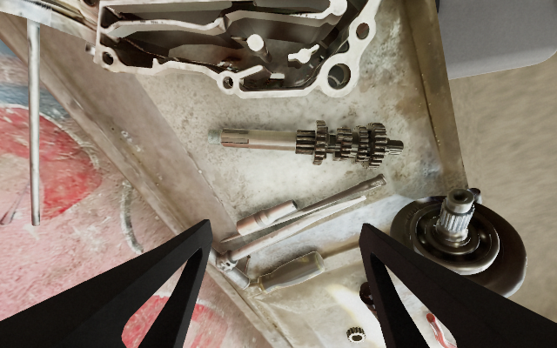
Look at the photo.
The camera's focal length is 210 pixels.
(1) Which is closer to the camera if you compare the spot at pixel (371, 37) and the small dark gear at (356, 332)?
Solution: The spot at pixel (371, 37)
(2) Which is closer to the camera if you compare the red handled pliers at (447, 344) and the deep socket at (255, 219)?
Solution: The deep socket
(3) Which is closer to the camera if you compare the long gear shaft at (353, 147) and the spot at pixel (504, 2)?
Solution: The long gear shaft at (353, 147)
